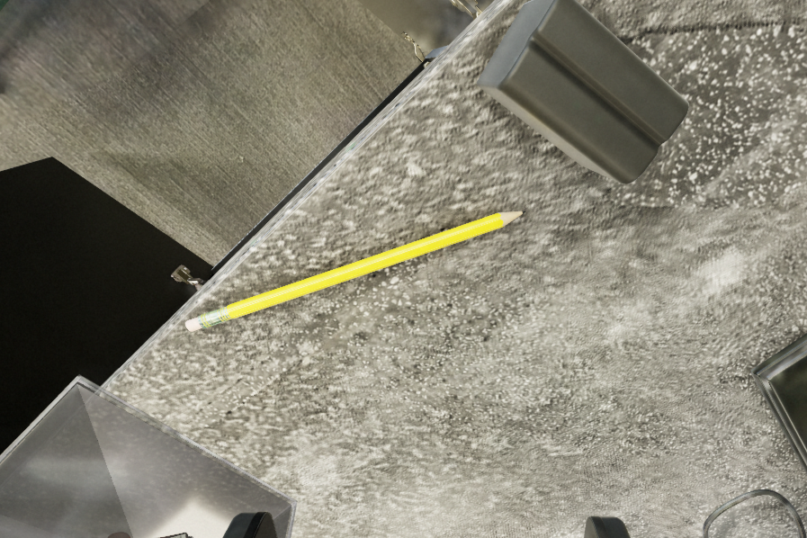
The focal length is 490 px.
### Must the end effector translate rightward to align with the dark grey block at (616, 116)?
Yep.

### Is the gripper to the left of the yellow pencil at (281, 291) in the image?
Nope.

### am i left of the surface at (543, 92)
Yep.

### the move, not forward, that aims the claw at the surface at (499, 133)? I need it in centimeters. Number only. Count right and up as positive.
(+2.7, +8.0)

### How far forward of the tool tip is the yellow pencil at (281, 291), along the tool axis? I need it in centimeters. Number only.
16.8

### From what the wrist cam shows, up or down to be dead-on the surface at (543, 92)?
up

